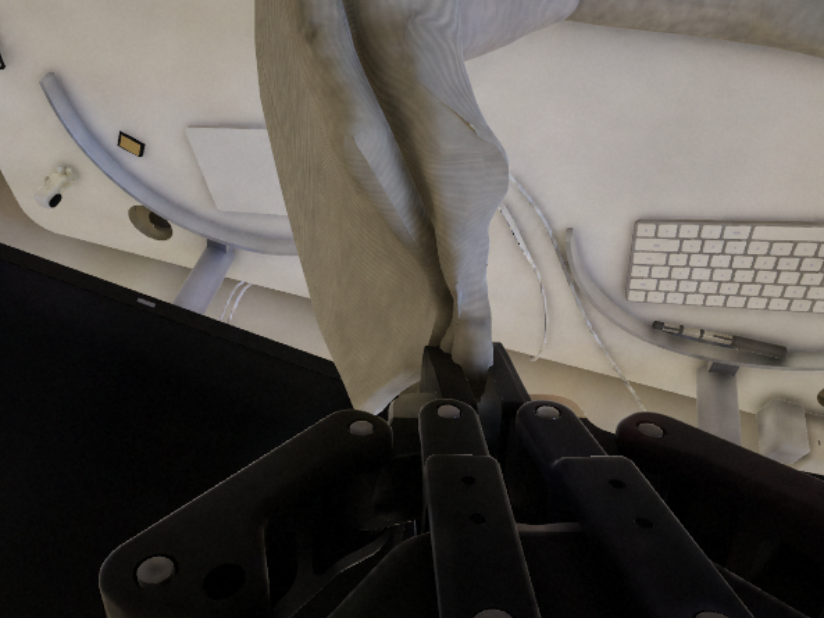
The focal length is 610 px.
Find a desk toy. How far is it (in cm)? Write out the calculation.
Position in the image: (49, 190)
Opposite edges: (39, 206), (67, 168)
Apparent size = sqrt((67 - 39)^2 + (206 - 168)^2) = 47 px
True size ≈ 6.4 cm
Distance from the camera = focal length * true size / apparent size = 610 * 6.4 / 47 = 83.1 cm
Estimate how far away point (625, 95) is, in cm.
51.8
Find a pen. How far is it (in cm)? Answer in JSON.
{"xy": [732, 340], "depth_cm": 68.6}
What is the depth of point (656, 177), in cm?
56.9
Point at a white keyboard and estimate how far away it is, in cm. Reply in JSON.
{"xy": [681, 250], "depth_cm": 61.5}
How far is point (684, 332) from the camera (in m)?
0.700
